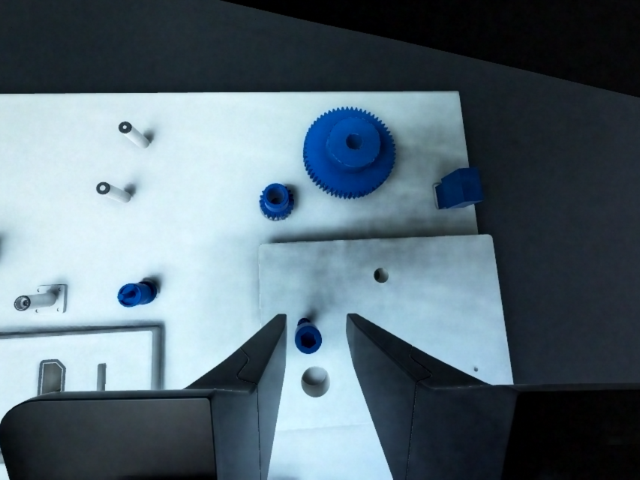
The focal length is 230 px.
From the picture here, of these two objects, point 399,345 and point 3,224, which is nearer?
point 399,345

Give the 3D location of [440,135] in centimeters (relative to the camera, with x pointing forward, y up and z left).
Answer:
(18.1, 7.7, -8.6)

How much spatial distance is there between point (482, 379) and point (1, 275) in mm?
301

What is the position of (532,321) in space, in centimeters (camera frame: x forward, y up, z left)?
(18.0, -5.7, -14.7)

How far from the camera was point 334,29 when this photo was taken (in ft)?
0.61

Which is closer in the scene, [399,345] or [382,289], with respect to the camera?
[399,345]

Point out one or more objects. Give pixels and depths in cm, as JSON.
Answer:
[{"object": "small blue cylinder", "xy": [129, 298], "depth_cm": 12.2}, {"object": "small blue bolt", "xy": [304, 329], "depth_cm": 10.9}]

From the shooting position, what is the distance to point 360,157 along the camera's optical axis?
0.483ft

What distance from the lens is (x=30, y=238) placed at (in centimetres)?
13.1

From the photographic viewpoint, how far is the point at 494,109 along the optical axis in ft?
0.65

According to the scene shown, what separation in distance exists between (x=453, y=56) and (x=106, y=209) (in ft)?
0.93

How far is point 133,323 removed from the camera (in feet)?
0.44

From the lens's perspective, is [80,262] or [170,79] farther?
[170,79]

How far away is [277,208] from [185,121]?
96 millimetres

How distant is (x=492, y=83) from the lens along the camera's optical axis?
200 mm

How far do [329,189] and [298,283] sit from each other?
0.208ft

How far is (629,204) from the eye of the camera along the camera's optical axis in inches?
8.00

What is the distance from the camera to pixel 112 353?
124 mm
